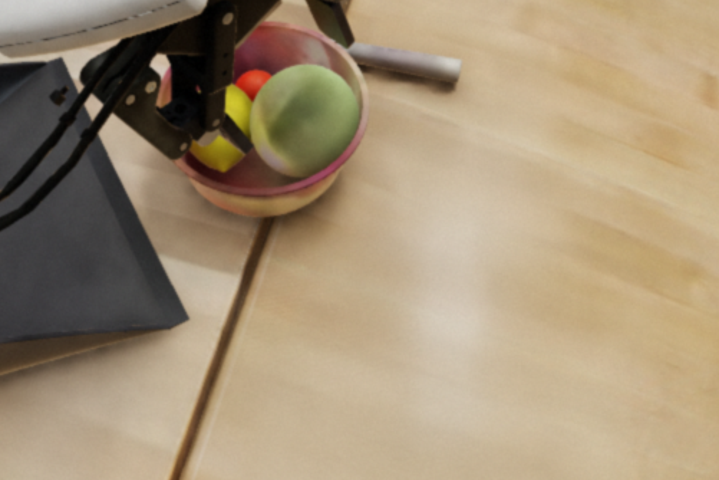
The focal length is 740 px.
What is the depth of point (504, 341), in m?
0.400
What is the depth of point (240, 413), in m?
0.387
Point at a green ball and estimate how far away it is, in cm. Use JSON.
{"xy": [302, 114], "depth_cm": 38.9}
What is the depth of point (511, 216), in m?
0.434
